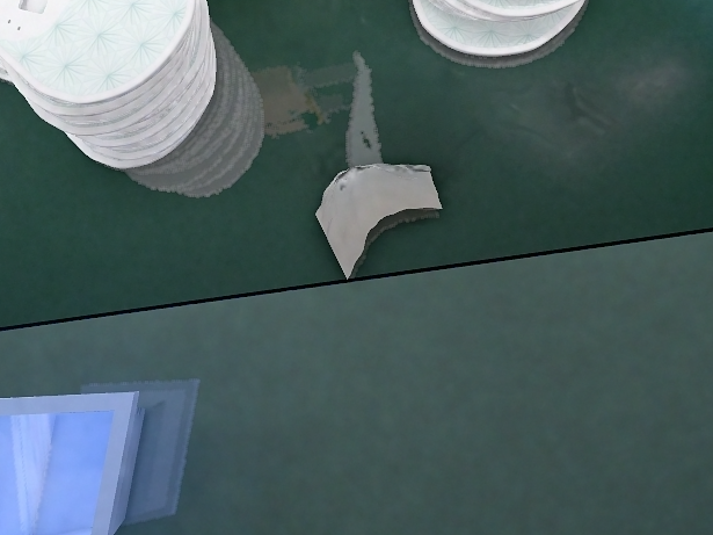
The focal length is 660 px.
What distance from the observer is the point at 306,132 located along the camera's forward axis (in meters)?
0.668

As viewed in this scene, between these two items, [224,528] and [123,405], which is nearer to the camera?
[123,405]

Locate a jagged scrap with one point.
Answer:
[365,195]

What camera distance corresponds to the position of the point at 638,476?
0.619 metres

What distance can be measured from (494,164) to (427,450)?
11.30 inches

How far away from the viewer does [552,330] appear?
63.7cm

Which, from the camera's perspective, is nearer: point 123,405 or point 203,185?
point 123,405

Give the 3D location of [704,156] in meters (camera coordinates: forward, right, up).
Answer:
(0.651, 0.335, 0.107)

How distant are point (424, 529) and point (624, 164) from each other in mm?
401

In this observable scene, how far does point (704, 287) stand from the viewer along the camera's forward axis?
0.637 m

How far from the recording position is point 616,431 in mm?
624

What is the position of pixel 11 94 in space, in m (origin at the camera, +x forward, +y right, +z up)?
(0.684, -0.364, 0.181)

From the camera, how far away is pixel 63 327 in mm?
654

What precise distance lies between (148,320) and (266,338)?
12.0cm

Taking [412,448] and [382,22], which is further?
[382,22]

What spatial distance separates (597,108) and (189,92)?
1.304 feet

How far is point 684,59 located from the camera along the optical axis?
26.10 inches

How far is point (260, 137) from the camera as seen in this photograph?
2.196 feet
